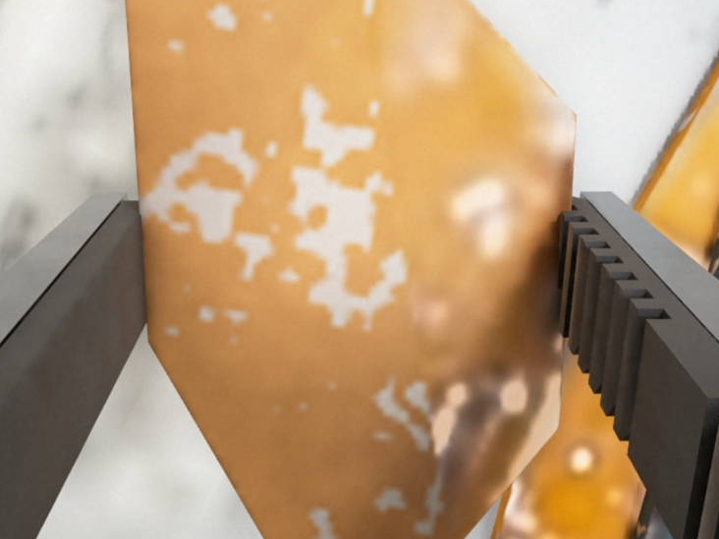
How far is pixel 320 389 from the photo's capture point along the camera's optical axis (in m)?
0.09

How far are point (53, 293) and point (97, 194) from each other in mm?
28

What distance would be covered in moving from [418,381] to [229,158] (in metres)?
0.03

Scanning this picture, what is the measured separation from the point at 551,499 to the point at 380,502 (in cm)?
4.8

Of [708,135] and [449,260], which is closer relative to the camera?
[449,260]

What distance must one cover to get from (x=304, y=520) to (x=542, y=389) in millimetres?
30

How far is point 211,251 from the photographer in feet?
0.30

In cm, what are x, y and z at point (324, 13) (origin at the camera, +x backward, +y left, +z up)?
(-8.7, 0.4, 2.6)

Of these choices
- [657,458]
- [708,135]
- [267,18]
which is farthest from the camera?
[708,135]

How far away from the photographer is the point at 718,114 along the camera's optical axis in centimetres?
12.7

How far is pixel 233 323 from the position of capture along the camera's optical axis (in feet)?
0.30

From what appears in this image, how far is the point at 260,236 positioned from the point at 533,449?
3.8 cm

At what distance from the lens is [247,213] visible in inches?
3.56

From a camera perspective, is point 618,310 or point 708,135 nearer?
point 618,310

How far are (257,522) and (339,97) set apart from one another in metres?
0.05

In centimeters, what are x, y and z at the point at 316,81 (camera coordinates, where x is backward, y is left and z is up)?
(-8.8, 0.4, 1.9)

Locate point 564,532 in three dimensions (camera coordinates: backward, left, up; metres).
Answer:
(-0.134, -0.032, -0.041)

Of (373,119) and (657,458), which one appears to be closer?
(657,458)

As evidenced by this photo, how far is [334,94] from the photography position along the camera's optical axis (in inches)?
3.49

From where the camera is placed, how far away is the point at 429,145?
8.9 cm

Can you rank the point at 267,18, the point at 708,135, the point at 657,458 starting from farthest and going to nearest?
the point at 708,135, the point at 267,18, the point at 657,458

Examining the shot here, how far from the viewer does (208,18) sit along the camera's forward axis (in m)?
0.09

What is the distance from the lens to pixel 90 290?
0.07 meters
